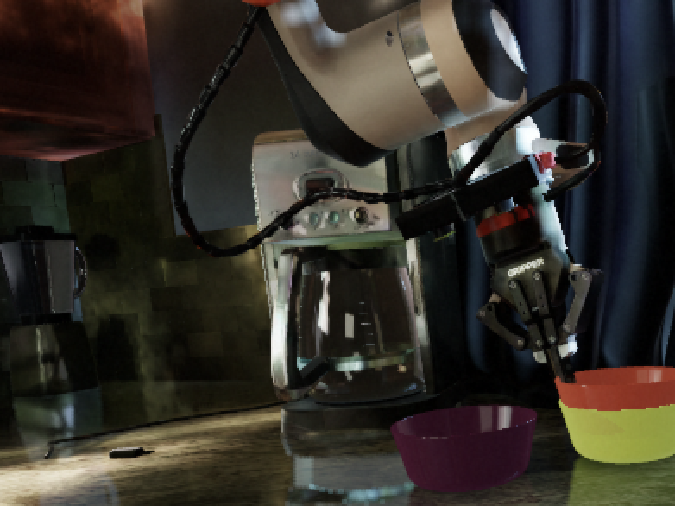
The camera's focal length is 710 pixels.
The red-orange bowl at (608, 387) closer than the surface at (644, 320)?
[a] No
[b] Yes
[b]
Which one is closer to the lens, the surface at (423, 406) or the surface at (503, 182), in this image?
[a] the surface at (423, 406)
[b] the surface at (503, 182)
[b]
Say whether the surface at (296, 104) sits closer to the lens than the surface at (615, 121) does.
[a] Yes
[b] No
[a]
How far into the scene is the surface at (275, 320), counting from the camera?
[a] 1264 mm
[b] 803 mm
[b]
